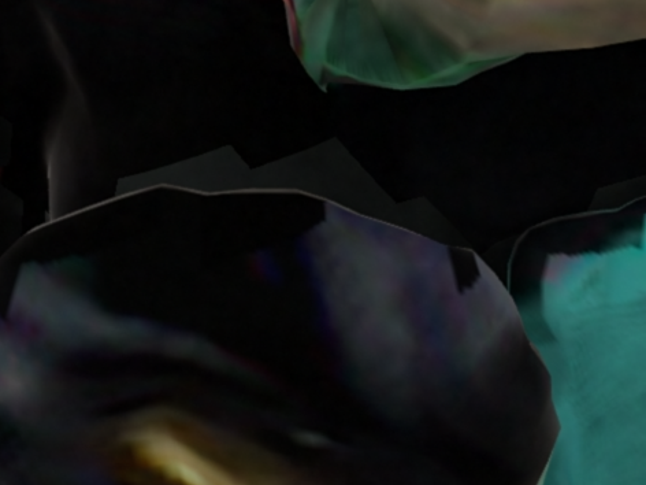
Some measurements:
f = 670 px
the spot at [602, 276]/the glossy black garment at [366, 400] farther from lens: The spot at [602, 276]
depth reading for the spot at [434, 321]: 9.0 centimeters
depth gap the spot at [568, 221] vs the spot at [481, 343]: 5.6 centimeters
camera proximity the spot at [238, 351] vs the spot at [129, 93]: The spot at [238, 351]
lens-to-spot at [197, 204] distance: 8.8 centimeters
